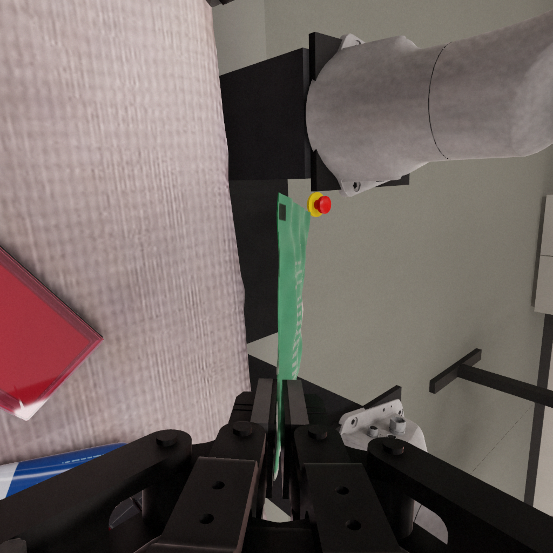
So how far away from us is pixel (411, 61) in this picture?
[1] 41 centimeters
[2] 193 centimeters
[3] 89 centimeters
[1] 41 centimeters
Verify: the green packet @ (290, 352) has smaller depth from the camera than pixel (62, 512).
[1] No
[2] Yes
[1] No
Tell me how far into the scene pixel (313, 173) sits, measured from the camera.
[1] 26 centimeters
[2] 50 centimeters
[2] 50 centimeters
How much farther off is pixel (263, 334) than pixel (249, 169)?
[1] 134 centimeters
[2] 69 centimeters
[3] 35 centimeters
[2] 69 centimeters
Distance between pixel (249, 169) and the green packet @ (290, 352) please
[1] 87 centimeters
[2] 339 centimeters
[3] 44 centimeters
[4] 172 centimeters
[3] 44 centimeters
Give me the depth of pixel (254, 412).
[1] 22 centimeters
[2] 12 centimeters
[2] 12 centimeters
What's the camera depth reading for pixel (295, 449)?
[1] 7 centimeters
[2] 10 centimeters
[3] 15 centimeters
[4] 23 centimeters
[2] 10 centimeters
